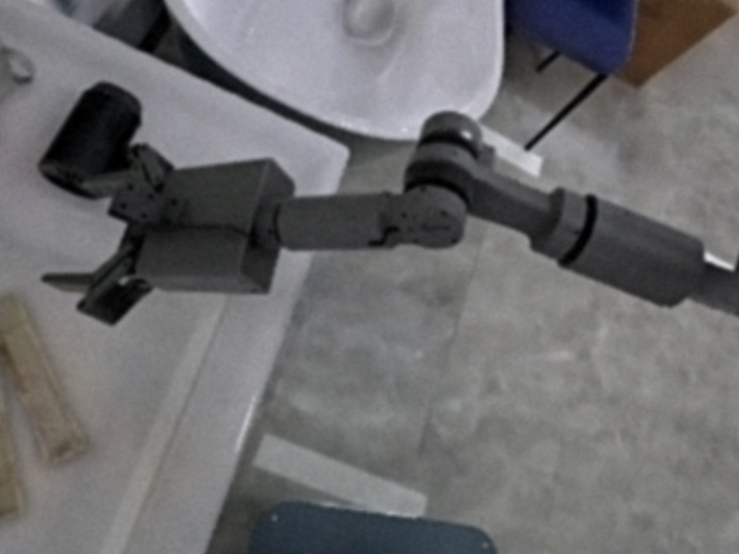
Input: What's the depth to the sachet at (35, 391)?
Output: 758 mm
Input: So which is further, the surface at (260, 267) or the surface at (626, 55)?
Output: The surface at (626, 55)
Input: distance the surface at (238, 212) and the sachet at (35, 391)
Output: 471 mm
